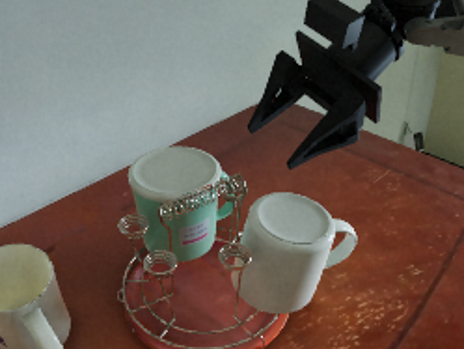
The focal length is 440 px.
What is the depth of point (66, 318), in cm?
40.0
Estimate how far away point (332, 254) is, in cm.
45.9
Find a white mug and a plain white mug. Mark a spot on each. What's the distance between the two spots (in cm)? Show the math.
White mug: at (17, 295), depth ≈ 42.9 cm
Plain white mug: at (289, 223), depth ≈ 40.0 cm
Gap across the image ≈ 30.9 cm
Depth gap = 42.9 - 40.0 = 2.9 cm
Distance = sqrt(gap across the image^2 + depth gap^2) = sqrt(30.9^2 + 2.9^2) = 31.0 cm
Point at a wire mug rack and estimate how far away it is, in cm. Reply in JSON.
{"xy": [198, 329], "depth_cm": 42.6}
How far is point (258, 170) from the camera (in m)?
0.696
